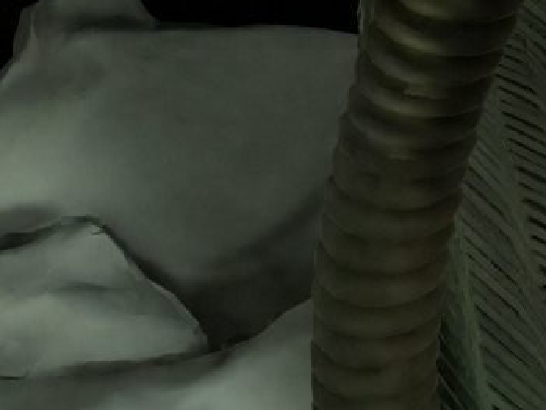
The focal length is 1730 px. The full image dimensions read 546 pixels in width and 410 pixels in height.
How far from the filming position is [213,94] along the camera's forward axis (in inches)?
17.47

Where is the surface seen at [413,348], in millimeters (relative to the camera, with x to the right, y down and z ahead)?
(13, 14, 164)

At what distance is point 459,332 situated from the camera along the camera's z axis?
264 millimetres

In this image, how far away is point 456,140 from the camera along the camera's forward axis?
0.156 metres

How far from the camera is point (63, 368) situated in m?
0.429

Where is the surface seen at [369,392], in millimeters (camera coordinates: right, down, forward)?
(9, 18, 165)

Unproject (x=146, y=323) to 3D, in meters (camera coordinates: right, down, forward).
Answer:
(-0.031, 0.029, 0.428)

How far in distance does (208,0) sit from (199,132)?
39mm

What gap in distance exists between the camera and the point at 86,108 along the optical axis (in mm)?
440

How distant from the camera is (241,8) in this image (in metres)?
0.461

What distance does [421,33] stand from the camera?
150 millimetres

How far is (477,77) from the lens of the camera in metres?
0.153

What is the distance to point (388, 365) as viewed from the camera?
0.165 meters

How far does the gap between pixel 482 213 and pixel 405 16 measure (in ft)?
0.623
